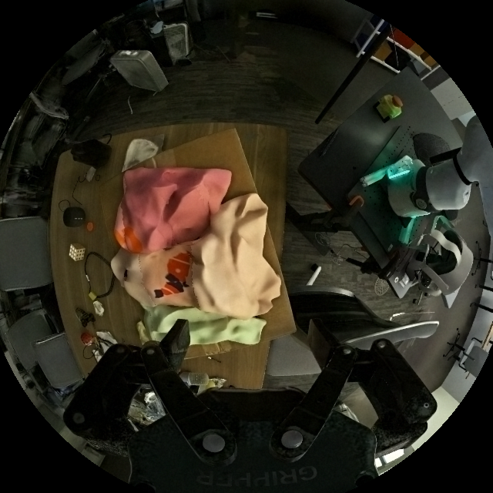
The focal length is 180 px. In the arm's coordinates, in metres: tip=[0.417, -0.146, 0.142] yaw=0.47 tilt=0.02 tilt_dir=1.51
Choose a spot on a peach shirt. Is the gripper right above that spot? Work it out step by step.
Peach shirt: at (214, 270)
Going straight down, the gripper lands at: (246, 272)
Gap right in the image ≈ -0.049 m
Gap up in the image ≈ 0.009 m
Image right, in the arm's axes = (cos(yaw), sin(yaw)) = (cos(0.47), sin(0.47)) = (0.892, 0.453)
Image up, in the arm's axes = (-sin(yaw), cos(yaw)) = (-0.453, 0.892)
Move = gap right × image right + gap up × image up = -0.049 × (0.892, 0.453) + 0.009 × (-0.453, 0.892) = (-0.048, -0.014) m
Goal = tip + move = (0.417, -0.146) + (-0.048, -0.014) = (0.369, -0.160) m
Length of the move = √((-0.048)² + (-0.014)²) = 0.050 m
Lined up (within 0.02 m)? 0.050 ≥ 0.02, so no
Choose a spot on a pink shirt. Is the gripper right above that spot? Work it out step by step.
Pink shirt: at (188, 201)
Going straight down, the gripper lands at: (246, 272)
Gap right in the image ≈ -0.095 m
Gap up in the image ≈ 0.119 m
Image right, in the arm's axes = (cos(yaw), sin(yaw)) = (cos(0.47), sin(0.47)) = (0.892, 0.453)
Image up, in the arm's axes = (-sin(yaw), cos(yaw)) = (-0.453, 0.892)
Move = gap right × image right + gap up × image up = -0.095 × (0.892, 0.453) + 0.119 × (-0.453, 0.892) = (-0.139, 0.063) m
Goal = tip + move = (0.417, -0.146) + (-0.139, 0.063) = (0.278, -0.083) m
Length of the move = √((-0.139)² + 0.063²) = 0.153 m
Lined up (within 0.02 m)? 0.153 ≥ 0.02, so no
